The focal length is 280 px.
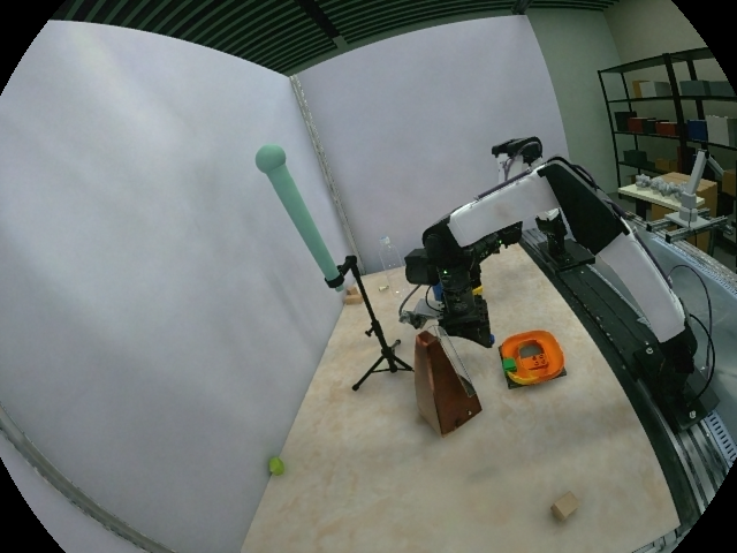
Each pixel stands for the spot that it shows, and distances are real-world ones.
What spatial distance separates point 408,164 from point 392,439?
97.5 centimetres

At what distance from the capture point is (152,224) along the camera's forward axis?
1.163 ft

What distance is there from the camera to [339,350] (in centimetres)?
80.1

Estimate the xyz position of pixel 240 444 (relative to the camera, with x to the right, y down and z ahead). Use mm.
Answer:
(-235, 307, 417)

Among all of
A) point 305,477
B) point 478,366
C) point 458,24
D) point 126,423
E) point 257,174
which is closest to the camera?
point 126,423

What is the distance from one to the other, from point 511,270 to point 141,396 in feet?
3.308

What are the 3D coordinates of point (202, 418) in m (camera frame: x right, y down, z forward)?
(-0.269, 0.230, 0.362)

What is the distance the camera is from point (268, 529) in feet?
1.113

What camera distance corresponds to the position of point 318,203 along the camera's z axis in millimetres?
1025

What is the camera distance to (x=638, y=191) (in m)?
1.256

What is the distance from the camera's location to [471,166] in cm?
103.0

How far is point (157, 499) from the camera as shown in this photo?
0.224 m

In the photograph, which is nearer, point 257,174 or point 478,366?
point 478,366

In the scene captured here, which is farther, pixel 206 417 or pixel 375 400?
pixel 375 400

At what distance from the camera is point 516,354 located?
52.4cm

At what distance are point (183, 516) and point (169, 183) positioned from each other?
0.548 m

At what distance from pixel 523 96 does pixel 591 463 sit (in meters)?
1.200
